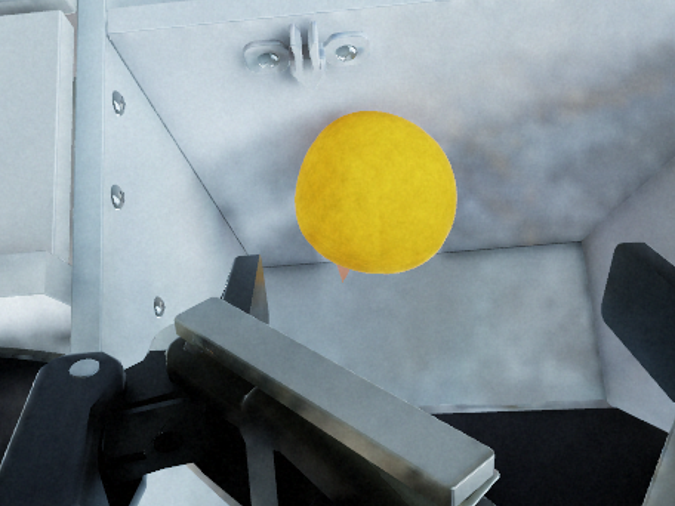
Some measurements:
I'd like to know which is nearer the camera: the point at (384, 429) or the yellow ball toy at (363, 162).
The point at (384, 429).
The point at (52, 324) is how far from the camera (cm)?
Depth: 19.6 centimeters.
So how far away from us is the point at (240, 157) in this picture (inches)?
Looks like 11.2 inches.
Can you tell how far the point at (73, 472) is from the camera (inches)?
I'd estimate 3.1 inches.
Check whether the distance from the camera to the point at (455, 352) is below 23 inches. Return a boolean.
true
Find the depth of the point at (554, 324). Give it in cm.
About 43.5 centimeters from the camera.
